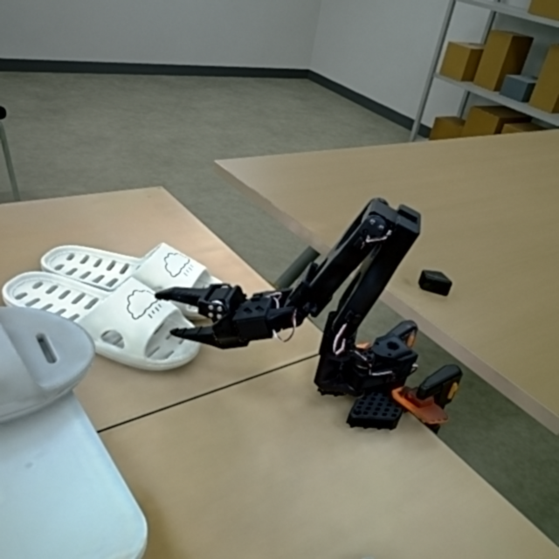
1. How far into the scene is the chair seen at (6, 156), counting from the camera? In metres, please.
2.182 m
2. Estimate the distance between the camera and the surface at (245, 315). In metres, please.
0.608 m
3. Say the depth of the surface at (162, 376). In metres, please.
0.664 m
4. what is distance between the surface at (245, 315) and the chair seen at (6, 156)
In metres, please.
1.936 m
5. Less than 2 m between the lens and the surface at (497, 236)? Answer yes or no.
Yes
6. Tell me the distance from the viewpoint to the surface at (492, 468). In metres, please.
1.602 m
